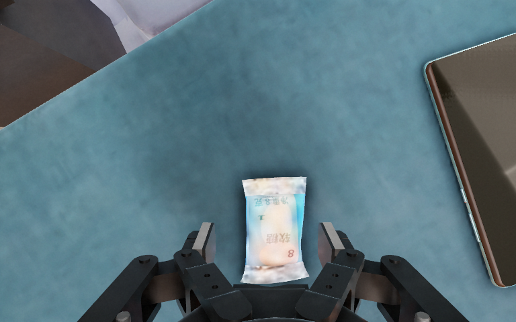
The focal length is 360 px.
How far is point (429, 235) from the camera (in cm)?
25.3
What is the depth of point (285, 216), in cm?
23.8
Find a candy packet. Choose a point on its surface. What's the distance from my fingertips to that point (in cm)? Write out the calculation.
Where the fingertips would meet: pixel (266, 238), depth ≈ 21.5 cm
Candy packet: pixel (277, 221), depth ≈ 23.8 cm
Forward = object depth - fingertip depth = 23.8 - 21.5 = 2.3 cm
Right of the fingertips ≈ 0.8 cm
Down from the fingertips ≈ -0.6 cm
Distance = √(forward² + right² + down²) = √(2.3² + 0.8² + (-0.6)²) = 2.5 cm
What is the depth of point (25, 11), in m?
0.296
